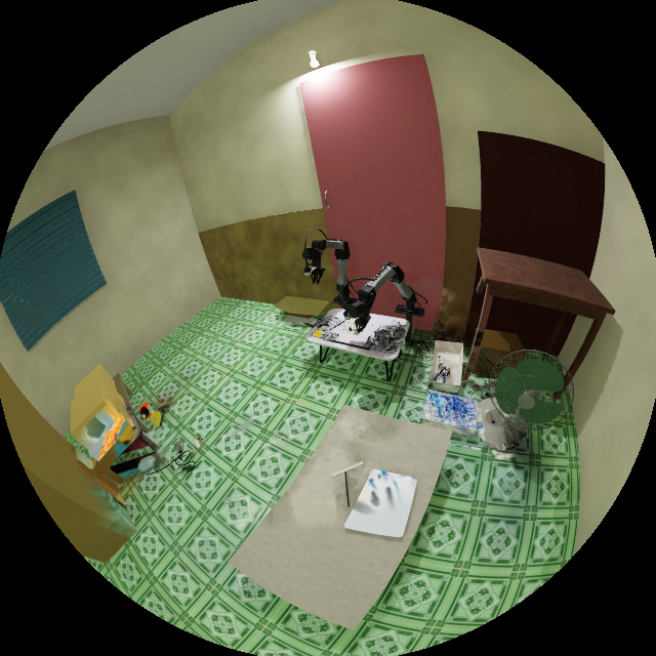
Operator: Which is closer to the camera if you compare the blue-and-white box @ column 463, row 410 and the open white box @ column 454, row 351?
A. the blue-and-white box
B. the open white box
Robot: A.
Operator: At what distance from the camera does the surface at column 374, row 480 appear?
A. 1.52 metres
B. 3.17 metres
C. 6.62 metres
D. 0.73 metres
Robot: D.
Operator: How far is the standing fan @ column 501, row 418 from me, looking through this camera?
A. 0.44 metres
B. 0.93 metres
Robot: B.
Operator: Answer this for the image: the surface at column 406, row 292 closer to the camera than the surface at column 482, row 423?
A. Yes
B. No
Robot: B.
